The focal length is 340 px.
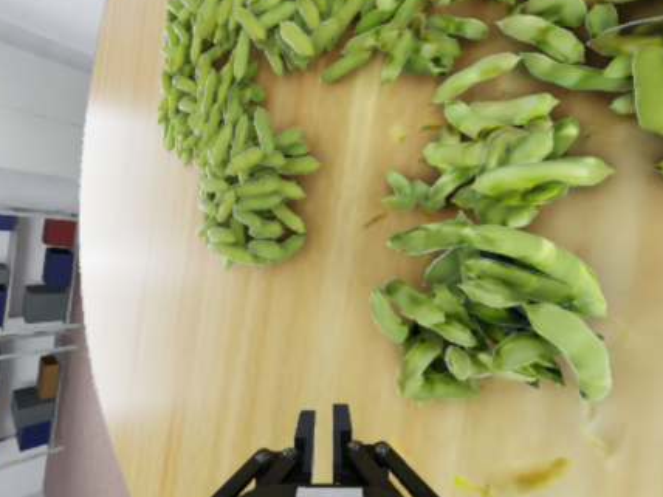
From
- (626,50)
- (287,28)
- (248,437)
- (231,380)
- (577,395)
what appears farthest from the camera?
(231,380)

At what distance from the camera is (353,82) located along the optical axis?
0.246 m

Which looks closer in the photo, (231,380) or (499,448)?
(499,448)

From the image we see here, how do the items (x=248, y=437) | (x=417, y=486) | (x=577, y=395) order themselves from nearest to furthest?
(x=417, y=486)
(x=577, y=395)
(x=248, y=437)

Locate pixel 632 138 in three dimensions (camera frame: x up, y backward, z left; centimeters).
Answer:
(4.8, -14.5, -12.9)

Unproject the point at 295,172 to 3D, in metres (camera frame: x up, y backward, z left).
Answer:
(0.060, -0.263, 0.029)

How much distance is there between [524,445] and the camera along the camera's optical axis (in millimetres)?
168

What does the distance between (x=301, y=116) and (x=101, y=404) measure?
566mm

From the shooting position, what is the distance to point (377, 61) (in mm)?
233

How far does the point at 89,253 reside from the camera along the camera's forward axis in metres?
0.647

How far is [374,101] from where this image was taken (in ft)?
0.766

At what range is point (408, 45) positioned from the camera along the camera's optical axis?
0.654 feet

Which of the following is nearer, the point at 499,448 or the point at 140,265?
the point at 499,448

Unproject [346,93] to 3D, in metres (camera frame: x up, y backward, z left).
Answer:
(0.117, -0.250, -0.010)

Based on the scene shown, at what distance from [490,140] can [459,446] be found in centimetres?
16.1

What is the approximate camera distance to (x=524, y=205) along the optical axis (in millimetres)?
159

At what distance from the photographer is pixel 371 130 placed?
234 mm

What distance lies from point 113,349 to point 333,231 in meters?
0.470

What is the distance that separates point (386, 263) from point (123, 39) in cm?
67.3

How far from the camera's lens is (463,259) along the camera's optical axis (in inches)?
6.37

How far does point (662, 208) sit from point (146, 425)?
535 mm

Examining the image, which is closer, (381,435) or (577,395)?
(577,395)
